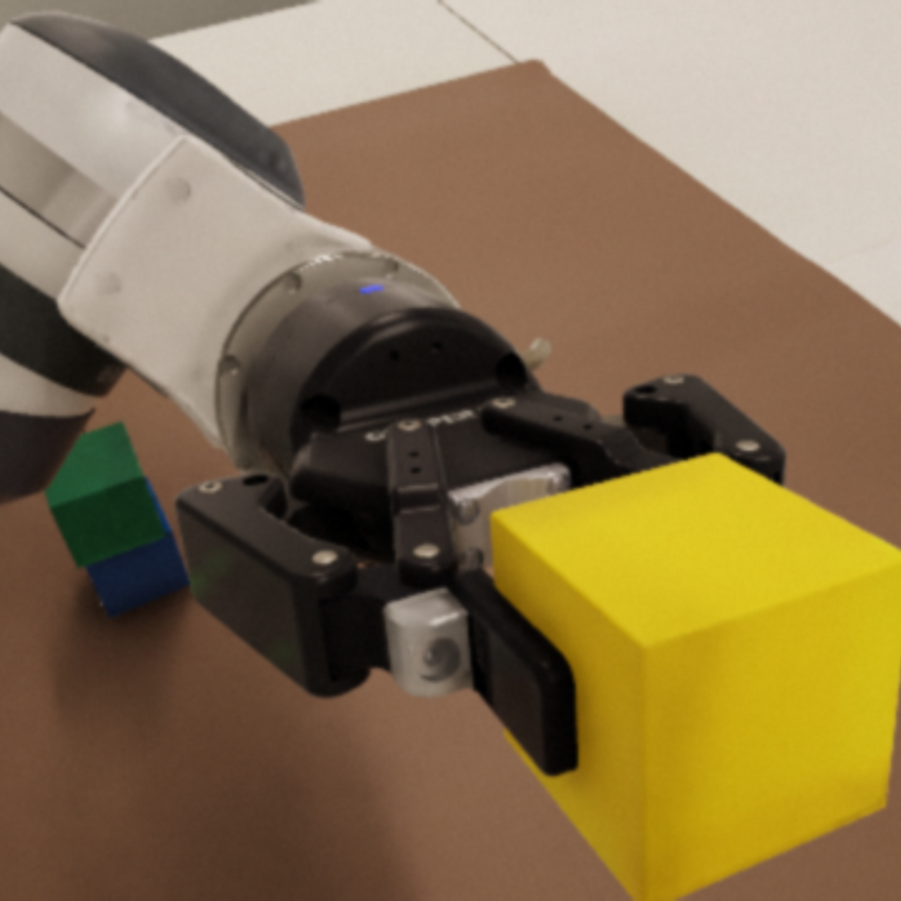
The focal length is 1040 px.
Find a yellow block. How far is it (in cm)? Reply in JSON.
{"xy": [674, 629], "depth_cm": 14.3}
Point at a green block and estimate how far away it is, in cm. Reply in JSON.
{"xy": [108, 514], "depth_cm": 53.8}
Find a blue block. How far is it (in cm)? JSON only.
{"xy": [156, 559], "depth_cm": 57.8}
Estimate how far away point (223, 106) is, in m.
0.351
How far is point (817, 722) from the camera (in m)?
0.160
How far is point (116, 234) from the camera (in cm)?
28.7
